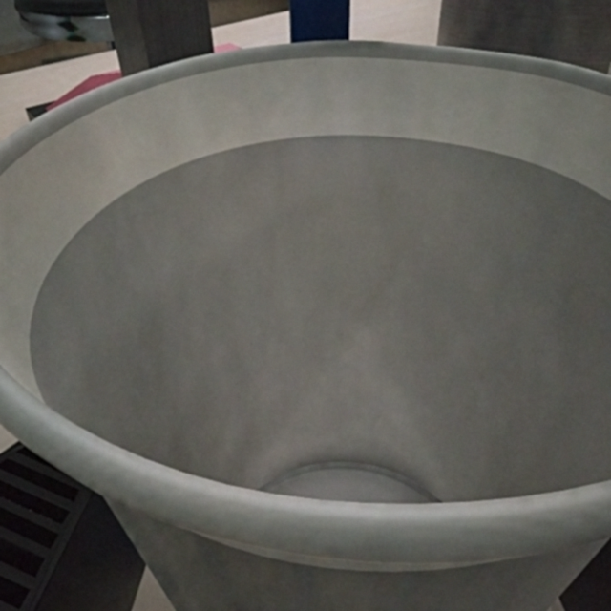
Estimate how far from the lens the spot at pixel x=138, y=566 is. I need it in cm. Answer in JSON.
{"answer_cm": 9.1}

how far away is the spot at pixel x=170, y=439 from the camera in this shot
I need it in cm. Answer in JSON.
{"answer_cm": 9.5}

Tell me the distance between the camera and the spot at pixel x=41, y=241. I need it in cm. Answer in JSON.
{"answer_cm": 6.2}

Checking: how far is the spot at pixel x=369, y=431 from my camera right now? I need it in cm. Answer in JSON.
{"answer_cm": 12.3}

